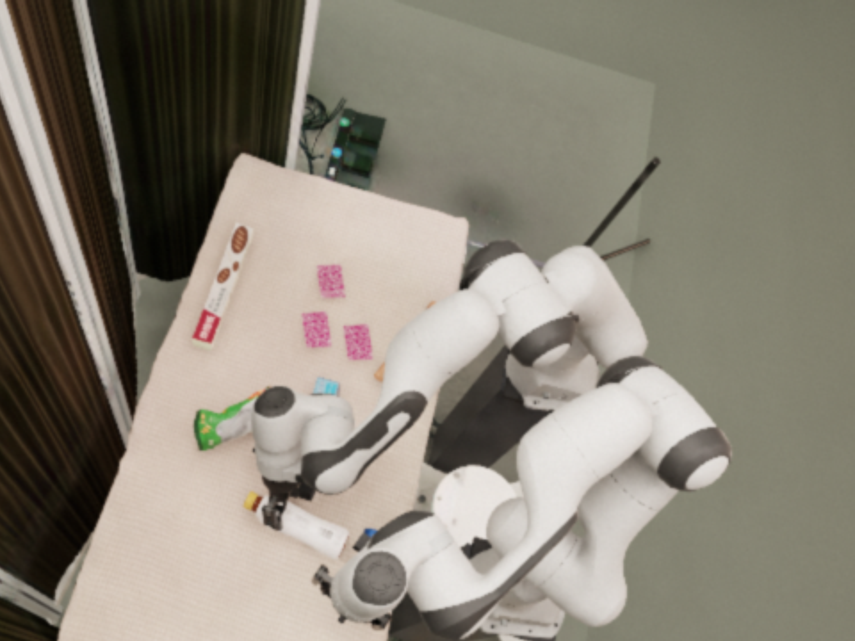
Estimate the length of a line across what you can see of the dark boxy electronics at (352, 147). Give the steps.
Physical size ≈ 15.7 cm
Opposite edges: (334, 143), (376, 154)
Apparent size = √((376 − 334)² + (154 − 143)²) = 43 px
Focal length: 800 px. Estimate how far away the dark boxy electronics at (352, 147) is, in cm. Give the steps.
Depth = focal length × physical size / apparent size = 800 × 15.7 / 43 = 292.1 cm
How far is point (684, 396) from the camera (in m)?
1.127
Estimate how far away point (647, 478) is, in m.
1.198
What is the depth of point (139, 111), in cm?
176.0
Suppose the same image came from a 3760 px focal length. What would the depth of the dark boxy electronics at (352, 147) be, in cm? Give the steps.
Depth = focal length × physical size / apparent size = 3760 × 15.7 / 43 = 1372.8 cm
